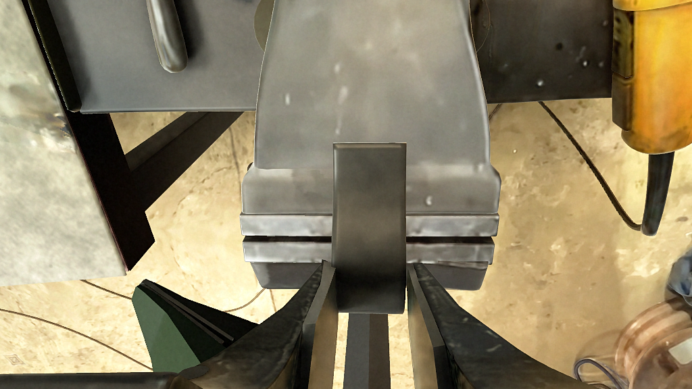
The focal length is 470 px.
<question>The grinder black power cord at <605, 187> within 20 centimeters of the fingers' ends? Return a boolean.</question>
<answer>False</answer>
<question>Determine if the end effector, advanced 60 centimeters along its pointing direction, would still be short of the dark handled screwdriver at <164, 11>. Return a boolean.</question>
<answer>False</answer>
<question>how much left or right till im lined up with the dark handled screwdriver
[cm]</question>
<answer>Left: 14.5 centimeters.</answer>
